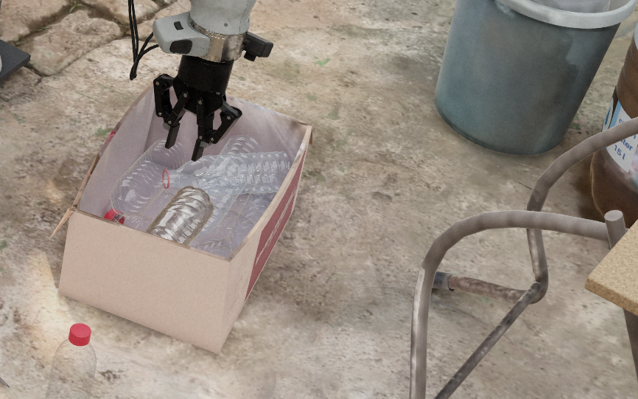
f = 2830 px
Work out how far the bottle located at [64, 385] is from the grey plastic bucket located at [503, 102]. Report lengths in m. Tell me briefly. Roughly 1.06 m.
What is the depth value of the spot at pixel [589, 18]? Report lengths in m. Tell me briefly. Looks like 4.58 m.
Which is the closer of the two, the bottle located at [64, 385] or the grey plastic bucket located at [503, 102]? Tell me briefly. The bottle, I think.
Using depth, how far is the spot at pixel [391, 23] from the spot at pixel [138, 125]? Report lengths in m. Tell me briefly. Straight line: 0.74 m.
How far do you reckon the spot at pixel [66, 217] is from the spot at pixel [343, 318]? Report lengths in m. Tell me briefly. Somewhere around 0.48 m.
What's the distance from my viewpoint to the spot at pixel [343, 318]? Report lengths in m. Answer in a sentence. I'd say 4.36 m.
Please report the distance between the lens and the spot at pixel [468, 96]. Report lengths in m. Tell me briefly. Estimated at 4.73 m.
